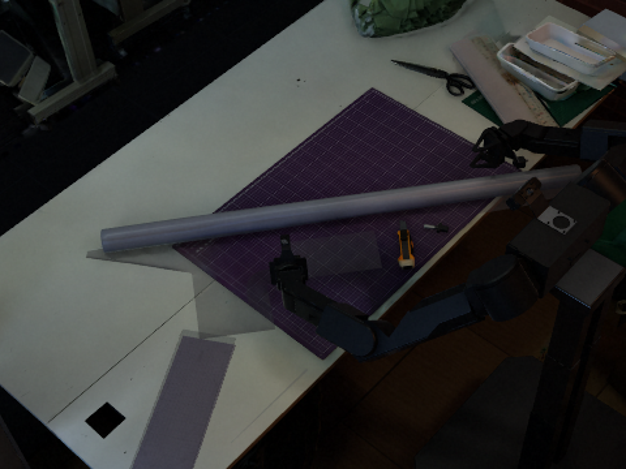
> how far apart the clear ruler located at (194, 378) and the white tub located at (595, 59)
I'd say 5.4 ft.
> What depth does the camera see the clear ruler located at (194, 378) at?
That's 8.5 ft.
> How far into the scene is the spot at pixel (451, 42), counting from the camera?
It's about 11.3 ft away.
